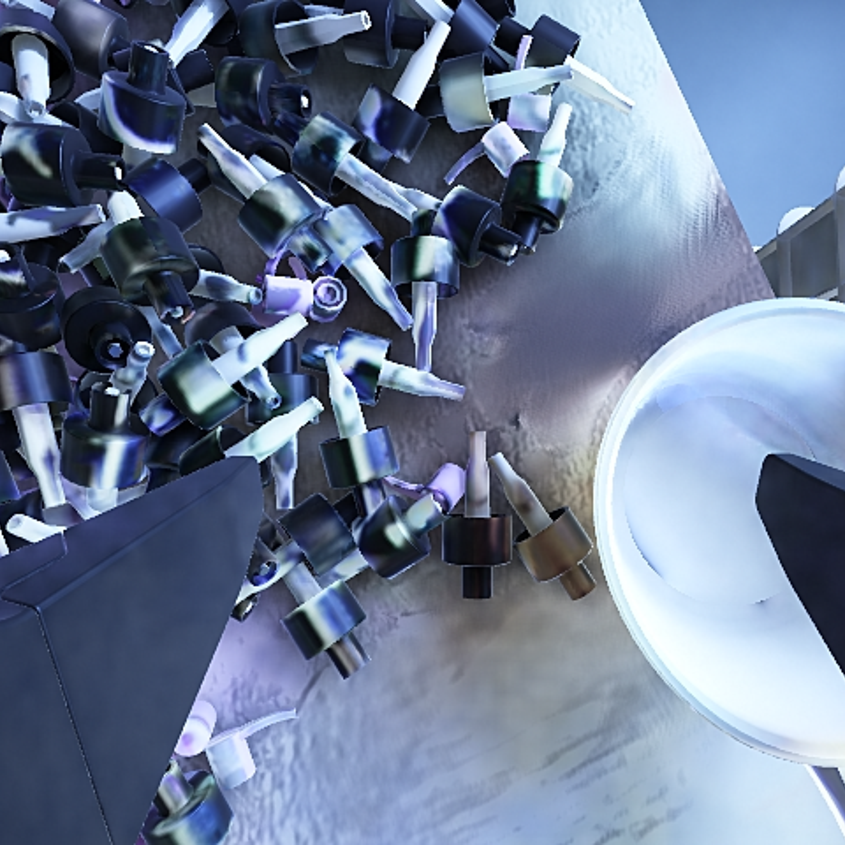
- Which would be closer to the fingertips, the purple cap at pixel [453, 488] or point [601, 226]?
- The purple cap at pixel [453, 488].
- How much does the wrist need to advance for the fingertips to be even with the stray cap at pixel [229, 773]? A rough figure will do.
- 9 centimeters.
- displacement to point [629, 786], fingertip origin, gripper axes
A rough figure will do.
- Right by 7 centimeters / down by 22 centimeters / forward by 11 centimeters.
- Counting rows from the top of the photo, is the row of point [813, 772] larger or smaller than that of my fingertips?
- Larger.
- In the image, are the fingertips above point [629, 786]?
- Yes.
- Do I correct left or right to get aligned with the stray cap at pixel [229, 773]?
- Left.
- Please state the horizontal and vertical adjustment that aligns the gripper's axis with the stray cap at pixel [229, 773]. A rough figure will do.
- Left by 10 centimeters / down by 19 centimeters.
